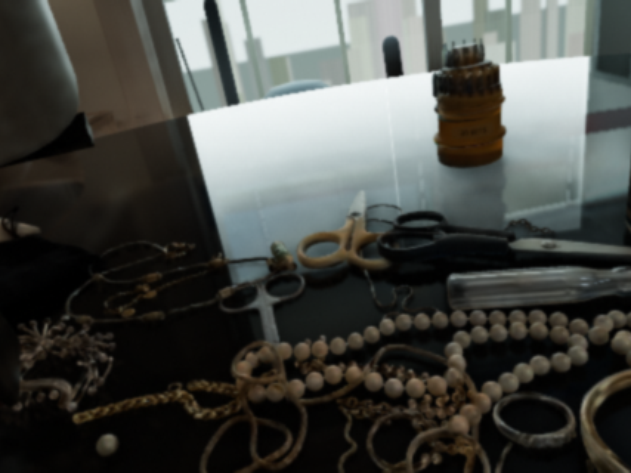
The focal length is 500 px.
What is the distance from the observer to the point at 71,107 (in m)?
0.110

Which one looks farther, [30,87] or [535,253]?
[535,253]

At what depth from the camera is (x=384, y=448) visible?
156 millimetres

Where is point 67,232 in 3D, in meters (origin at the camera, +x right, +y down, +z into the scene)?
(-0.194, -0.003, 0.396)

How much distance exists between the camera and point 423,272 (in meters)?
0.248

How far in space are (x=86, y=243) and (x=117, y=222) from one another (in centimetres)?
3.6

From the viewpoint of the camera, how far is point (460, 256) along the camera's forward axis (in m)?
0.257

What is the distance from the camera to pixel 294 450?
15.8cm

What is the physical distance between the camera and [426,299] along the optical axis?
0.227 m

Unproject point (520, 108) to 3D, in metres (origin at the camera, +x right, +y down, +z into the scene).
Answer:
(0.210, -0.131, 0.510)

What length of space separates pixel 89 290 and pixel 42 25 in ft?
0.735

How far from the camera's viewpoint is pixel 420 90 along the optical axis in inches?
27.16

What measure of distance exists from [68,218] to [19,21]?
0.373 metres

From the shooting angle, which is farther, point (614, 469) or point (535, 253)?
point (535, 253)

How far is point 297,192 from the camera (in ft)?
1.278

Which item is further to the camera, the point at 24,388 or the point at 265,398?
the point at 24,388

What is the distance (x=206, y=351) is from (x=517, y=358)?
12.8cm
